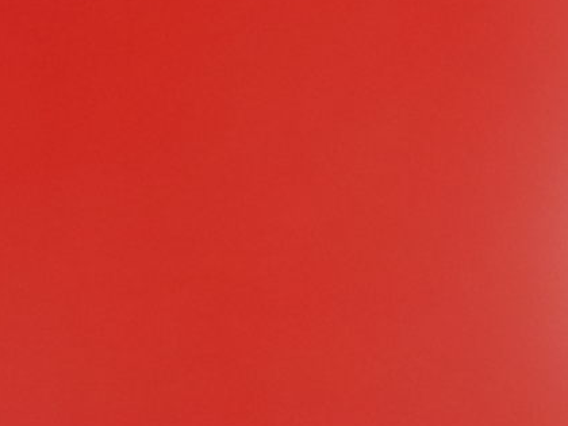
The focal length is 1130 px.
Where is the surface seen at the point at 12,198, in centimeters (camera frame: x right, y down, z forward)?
(-1.4, -0.1, 5.7)

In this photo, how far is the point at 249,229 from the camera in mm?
57

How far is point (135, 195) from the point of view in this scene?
57 millimetres

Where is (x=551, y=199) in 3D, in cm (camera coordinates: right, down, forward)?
(1.3, -0.1, 5.8)

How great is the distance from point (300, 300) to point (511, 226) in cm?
1.1

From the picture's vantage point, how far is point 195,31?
0.059 meters

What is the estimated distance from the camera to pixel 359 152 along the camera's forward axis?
0.058 m

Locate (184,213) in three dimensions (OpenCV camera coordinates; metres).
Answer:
(-0.005, 0.000, 0.057)

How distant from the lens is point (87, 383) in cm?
5.5

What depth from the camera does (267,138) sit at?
58 mm

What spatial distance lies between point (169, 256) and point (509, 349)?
1.7 centimetres

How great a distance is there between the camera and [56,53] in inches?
2.29

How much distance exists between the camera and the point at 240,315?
0.056 metres

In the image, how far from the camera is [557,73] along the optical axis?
0.195 feet
